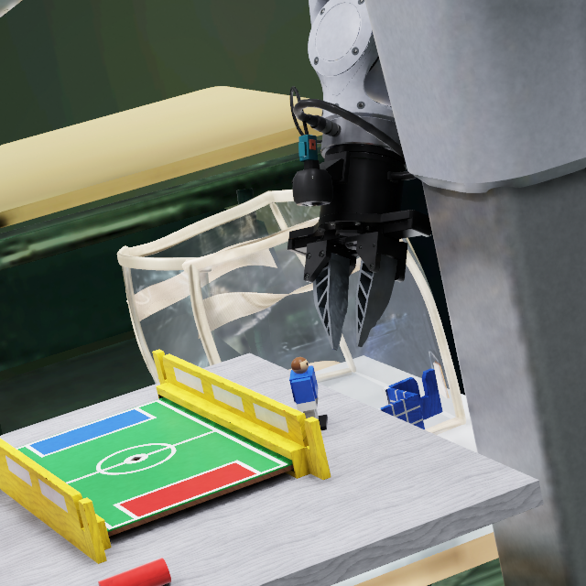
i need the depth for the side board at (278,423)
Use a full sentence.
The distance from the camera to the side board at (278,423) comes out to 1.4 m.
Of the blue goal at (401,394) and the blue keeper at (306,396), which sits deeper in the scene? Use a full sentence.
Between the blue goal at (401,394) and the blue keeper at (306,396), the one lying at greater depth is the blue goal.
In this picture, how far from the camera is the spot at (439,67)? Use a full sentence.
The range from the camera to the spot at (439,67) is 1.4 m.
Which sits closer to the camera, the spot at (273,138) or the spot at (222,93), in this frame? Use a full sentence.
Measured from the camera, the closer of the spot at (273,138) and the spot at (222,93) is the spot at (273,138).
How far apart, point to point, are the blue goal at (401,394) and the spot at (273,138)? Use a full sentence.
The spot at (273,138) lies at a distance from the blue goal at (401,394) of about 1.3 m.
How far from the camera would you say the spot at (189,386) is? Use a full sentence.
From where the picture was taken, the spot at (189,386) is about 1.5 m away.
What's the depth to the spot at (119,489)? Use a full sentence.
From the look of it, the spot at (119,489) is 1.4 m from the camera.
